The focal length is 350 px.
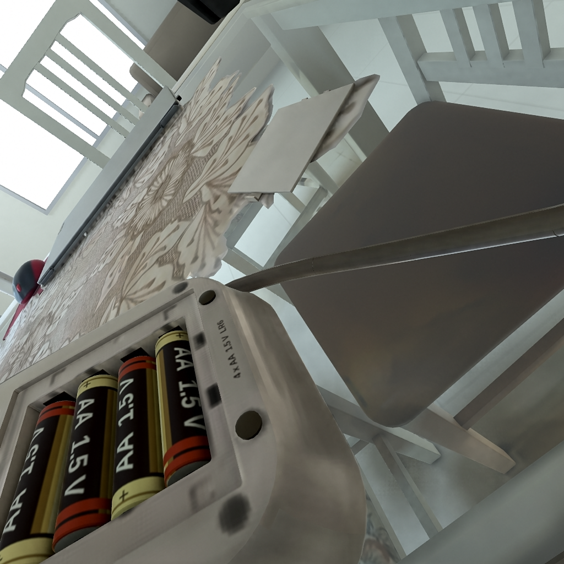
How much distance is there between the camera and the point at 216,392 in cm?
9.0

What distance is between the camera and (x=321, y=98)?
201 mm

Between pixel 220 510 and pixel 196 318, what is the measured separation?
0.198 ft

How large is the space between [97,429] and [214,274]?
105 mm

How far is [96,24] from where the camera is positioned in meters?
1.06

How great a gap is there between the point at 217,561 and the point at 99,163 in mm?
1335

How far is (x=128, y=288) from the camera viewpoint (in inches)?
11.19

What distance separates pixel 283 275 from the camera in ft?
0.45

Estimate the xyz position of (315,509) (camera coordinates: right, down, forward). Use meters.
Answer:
(0.007, 0.047, 0.071)

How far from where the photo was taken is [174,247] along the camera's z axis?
25.8cm

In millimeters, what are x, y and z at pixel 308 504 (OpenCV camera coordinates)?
(5, 45, 71)

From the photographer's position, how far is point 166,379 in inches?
4.03

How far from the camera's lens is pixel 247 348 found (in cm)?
9.7

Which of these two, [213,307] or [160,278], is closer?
[213,307]

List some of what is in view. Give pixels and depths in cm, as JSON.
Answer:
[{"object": "grey air hose", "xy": [536, 223], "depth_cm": 8.5}, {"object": "grey laptop", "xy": [146, 133], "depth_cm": 54.0}, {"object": "white battery cover", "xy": [289, 153], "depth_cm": 19.5}, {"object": "chair", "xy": [47, 37], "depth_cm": 102.1}]

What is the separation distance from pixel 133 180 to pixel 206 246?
35.7cm

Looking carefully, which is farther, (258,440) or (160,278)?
(160,278)

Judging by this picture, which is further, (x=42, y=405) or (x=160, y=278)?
(x=160, y=278)
